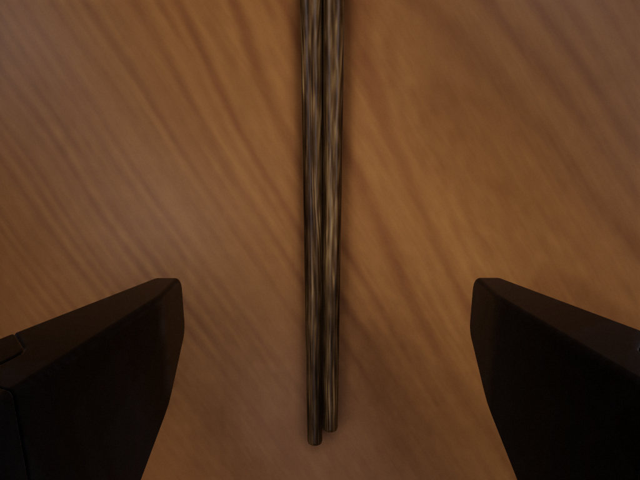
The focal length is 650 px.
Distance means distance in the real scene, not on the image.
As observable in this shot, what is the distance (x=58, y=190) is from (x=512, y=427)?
0.391 ft

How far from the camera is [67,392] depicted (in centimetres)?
7.0

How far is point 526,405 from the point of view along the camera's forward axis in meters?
0.09

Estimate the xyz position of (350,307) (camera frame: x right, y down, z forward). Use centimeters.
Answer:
(0.8, 1.7, 16.3)

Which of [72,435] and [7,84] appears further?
[7,84]

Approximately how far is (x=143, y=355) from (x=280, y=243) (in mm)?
73

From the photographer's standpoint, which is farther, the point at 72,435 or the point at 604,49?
the point at 604,49

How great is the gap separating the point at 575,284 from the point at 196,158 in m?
0.10

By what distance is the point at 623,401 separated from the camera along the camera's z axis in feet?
0.21

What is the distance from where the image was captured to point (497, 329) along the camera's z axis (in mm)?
97

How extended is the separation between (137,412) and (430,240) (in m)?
0.09

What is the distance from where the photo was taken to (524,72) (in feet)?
0.51

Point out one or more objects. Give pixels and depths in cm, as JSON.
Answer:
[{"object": "brown wooden chopstick", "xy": [307, 46], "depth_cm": 14.8}]

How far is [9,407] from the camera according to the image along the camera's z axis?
0.06m

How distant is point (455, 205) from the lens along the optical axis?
0.520 ft

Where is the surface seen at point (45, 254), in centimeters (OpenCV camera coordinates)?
(-6.8, 0.4, 16.2)

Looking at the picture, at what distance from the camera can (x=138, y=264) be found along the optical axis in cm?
16.2
